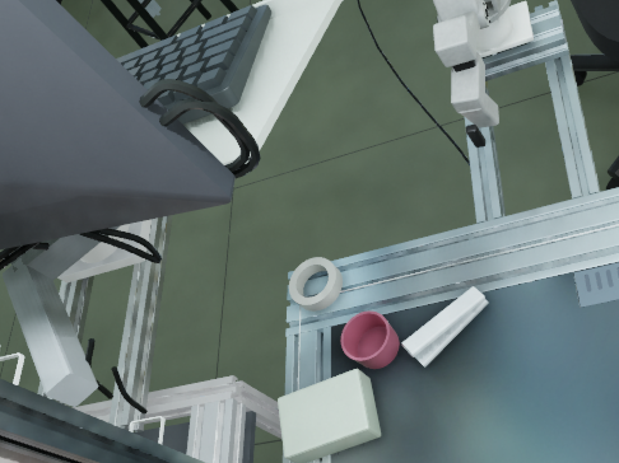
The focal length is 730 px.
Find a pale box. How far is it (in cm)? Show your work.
Pixel: (306, 431)
Opposite edges: (281, 433), (374, 400)
Size in the image = √((374 − 281)² + (433 − 400)²) = 99 px
Physical size ≈ 10.4 cm
Distance = focal length × physical size ÷ size in the image = 730 × 10.4 ÷ 99 = 76.7 cm
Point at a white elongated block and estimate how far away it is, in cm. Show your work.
Pixel: (434, 337)
Opposite edges: (412, 356), (478, 290)
Size in the image = √((478 − 412)² + (356 − 290)²) = 93 px
Physical size ≈ 10.2 cm
Distance = focal length × physical size ÷ size in the image = 730 × 10.2 ÷ 93 = 80.1 cm
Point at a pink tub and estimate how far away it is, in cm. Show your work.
Pixel: (372, 349)
Opposite edges: (349, 320), (390, 361)
Size in the image = √((390 − 349)² + (361 − 320)²) = 58 px
Physical size ≈ 6.4 cm
Distance = focal length × physical size ÷ size in the image = 730 × 6.4 ÷ 58 = 80.6 cm
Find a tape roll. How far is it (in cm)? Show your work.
Pixel: (319, 263)
Opposite edges: (296, 303), (334, 265)
Size in the image = √((334 − 296)² + (303 − 265)²) = 54 px
Physical size ≈ 6.3 cm
Distance = focal length × physical size ÷ size in the image = 730 × 6.3 ÷ 54 = 85.2 cm
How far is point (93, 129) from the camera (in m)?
0.330
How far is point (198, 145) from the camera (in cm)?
36.4
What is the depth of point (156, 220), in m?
1.025
